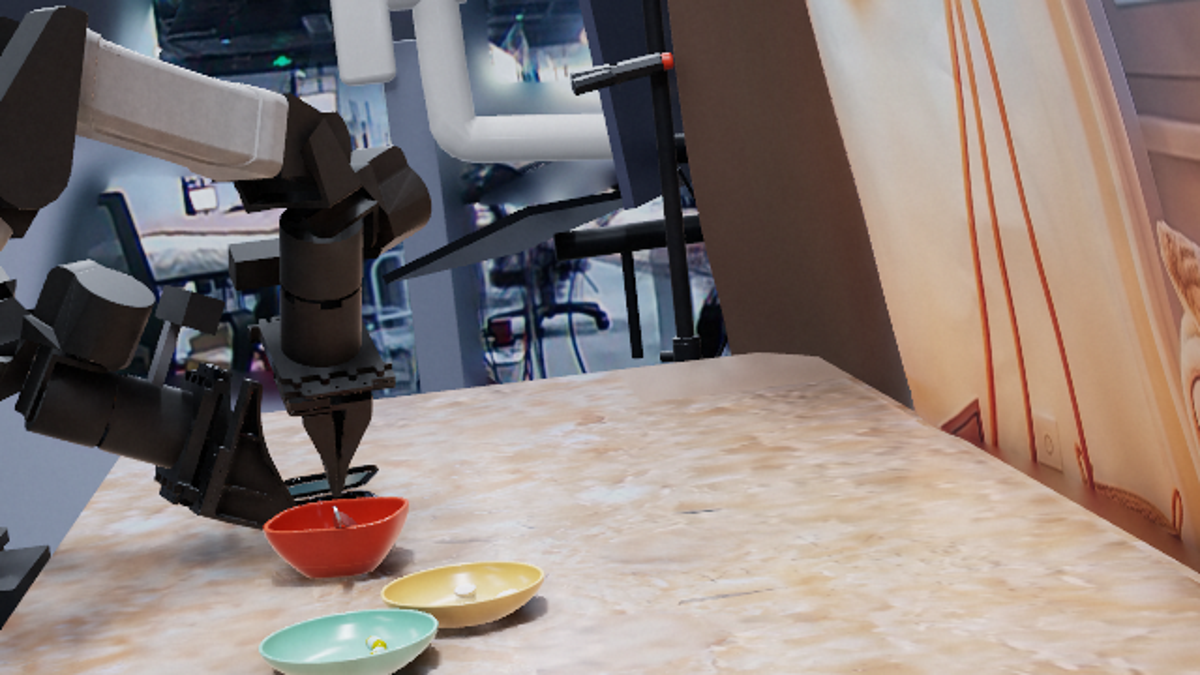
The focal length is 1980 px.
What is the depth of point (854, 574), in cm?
118.1
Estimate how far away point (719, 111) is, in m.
2.055
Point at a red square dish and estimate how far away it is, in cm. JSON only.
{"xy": [368, 540], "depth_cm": 129.0}
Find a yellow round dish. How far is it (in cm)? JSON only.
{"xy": [411, 587], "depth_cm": 121.1}
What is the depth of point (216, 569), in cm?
137.6
